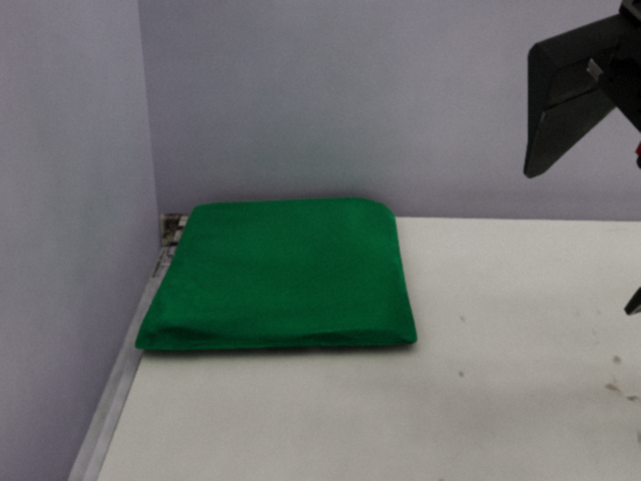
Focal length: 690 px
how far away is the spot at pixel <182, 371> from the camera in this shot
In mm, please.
434 millimeters

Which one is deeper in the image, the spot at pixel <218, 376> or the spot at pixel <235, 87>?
the spot at pixel <235, 87>

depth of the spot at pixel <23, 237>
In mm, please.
361 millimeters

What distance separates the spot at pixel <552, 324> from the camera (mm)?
487 millimeters

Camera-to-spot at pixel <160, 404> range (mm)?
407 millimeters

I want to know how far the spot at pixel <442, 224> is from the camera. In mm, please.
618 millimeters

